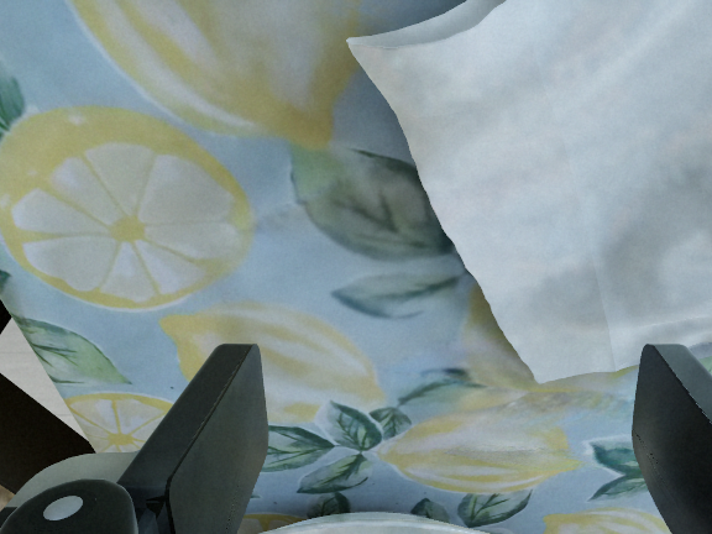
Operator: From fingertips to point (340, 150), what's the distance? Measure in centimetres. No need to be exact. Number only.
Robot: 9
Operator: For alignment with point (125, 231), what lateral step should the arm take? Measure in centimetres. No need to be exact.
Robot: left by 10
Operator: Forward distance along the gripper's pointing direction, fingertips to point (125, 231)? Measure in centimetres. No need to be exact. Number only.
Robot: 9
